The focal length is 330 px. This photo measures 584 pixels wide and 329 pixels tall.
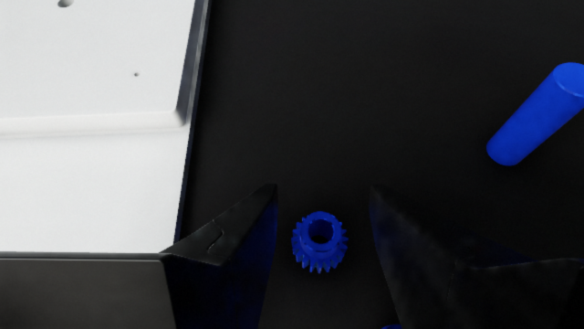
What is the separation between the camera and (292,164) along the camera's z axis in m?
0.157

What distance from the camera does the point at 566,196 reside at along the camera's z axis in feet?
0.476

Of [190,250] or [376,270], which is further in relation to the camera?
[376,270]

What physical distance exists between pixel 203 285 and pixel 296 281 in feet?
0.290

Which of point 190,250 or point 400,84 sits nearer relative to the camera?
point 190,250

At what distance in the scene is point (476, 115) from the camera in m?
0.168

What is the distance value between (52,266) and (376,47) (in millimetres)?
190

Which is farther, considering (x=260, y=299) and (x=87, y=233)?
(x=87, y=233)

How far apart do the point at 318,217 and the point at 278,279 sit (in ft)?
0.105

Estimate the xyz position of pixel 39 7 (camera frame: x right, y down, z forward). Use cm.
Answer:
(-14.4, -8.9, 18.8)

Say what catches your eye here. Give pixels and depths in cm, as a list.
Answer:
- blue cylinder [552, 113]: 12.0 cm
- small blue gear [303, 249]: 12.6 cm

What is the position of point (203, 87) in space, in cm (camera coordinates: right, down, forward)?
(-4.9, -4.3, 18.2)

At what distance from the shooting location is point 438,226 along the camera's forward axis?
0.244 feet

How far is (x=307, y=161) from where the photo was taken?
15.8cm

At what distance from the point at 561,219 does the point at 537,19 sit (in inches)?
5.16

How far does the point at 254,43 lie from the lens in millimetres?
197

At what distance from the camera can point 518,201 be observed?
145mm

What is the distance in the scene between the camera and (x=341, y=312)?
0.412 ft
